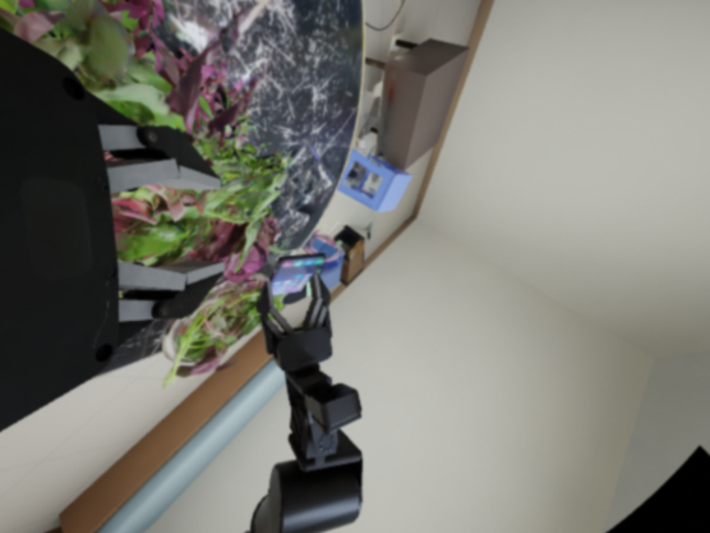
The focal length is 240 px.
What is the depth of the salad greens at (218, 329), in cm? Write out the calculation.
Physical size ≈ 24.3 cm
Opposite edges: (185, 376), (255, 278)
Size in pixels = sqrt((255 - 185)^2 + (376 - 278)^2) = 120 px
Distance = focal length * physical size / size in pixels = 240 * 24.3 / 120 = 48.6 cm
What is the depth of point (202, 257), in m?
0.36
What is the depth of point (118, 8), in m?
0.19
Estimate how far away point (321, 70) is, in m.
0.38
